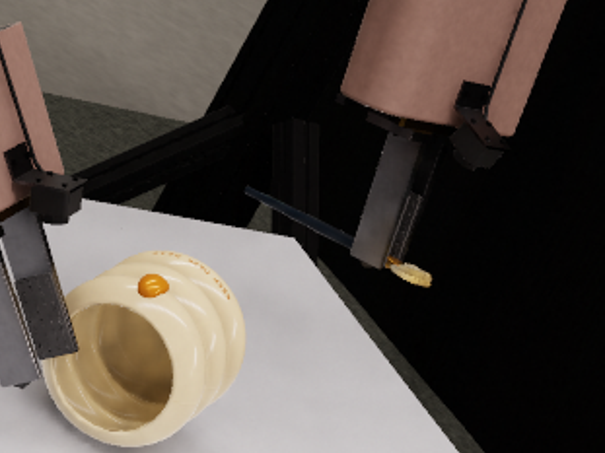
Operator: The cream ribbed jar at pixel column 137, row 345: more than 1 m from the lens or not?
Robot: Yes
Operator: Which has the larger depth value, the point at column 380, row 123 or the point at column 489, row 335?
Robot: The point at column 489, row 335
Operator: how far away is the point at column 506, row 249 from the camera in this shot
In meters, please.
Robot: ~3.36 m
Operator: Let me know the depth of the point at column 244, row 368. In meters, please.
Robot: ~1.77 m
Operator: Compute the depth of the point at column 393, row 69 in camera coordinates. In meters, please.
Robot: ~1.59 m
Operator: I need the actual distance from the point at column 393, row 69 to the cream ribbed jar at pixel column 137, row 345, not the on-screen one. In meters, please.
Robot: ~0.24 m
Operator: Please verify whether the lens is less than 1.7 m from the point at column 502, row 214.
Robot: No
